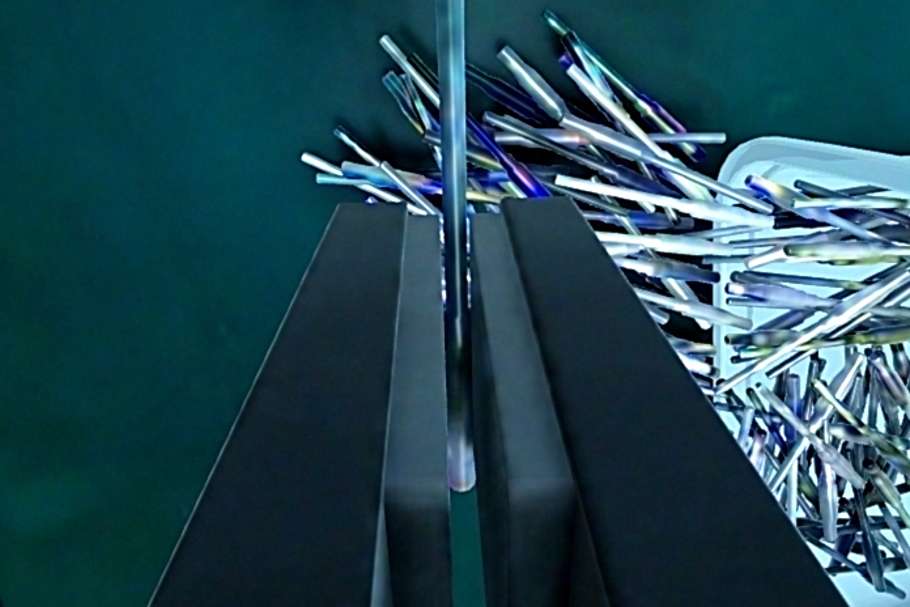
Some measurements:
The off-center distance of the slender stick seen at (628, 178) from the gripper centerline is 4.1 cm to the right.
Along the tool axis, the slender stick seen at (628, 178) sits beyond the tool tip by 8.5 cm.
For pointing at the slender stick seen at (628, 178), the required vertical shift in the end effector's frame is down.
